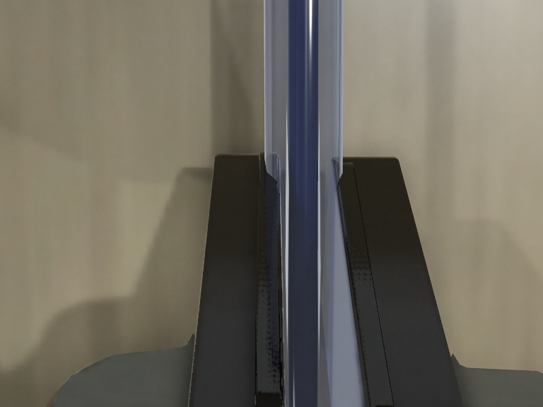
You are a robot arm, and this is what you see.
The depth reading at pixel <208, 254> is 7.0 cm.
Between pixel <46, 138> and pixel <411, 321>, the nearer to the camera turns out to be pixel <411, 321>.
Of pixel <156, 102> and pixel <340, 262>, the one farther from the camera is pixel <156, 102>.
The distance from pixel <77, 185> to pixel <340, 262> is 4.8 cm.
